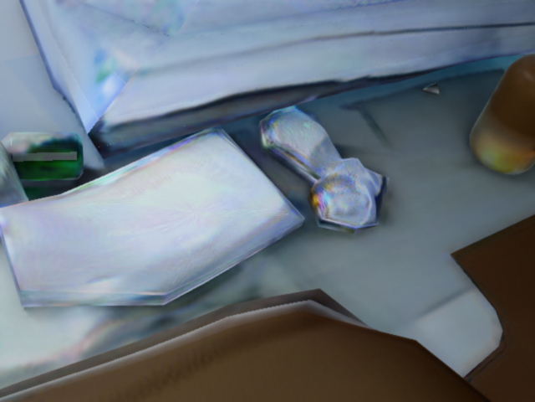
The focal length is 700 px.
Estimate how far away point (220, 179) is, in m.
0.55
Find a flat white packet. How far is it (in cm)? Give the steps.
Location: (174, 209)
Endpoints: (14, 282), (272, 183)
Span in pixels = sqrt((272 - 14)^2 + (282 - 183)^2) = 276 px
True span ≈ 20.9 cm
Distance from the camera = focal length * true span / span in pixels = 700 * 20.9 / 276 = 53.0 cm
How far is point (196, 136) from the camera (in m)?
0.60
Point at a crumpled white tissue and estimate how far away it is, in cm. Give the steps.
Location: (301, 136)
Endpoints: (258, 127), (378, 221)
Span in pixels = sqrt((378 - 258)^2 + (221 - 127)^2) = 152 px
True span ≈ 13.6 cm
Distance from the camera = focal length * true span / span in pixels = 700 * 13.6 / 152 = 62.6 cm
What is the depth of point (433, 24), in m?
0.67
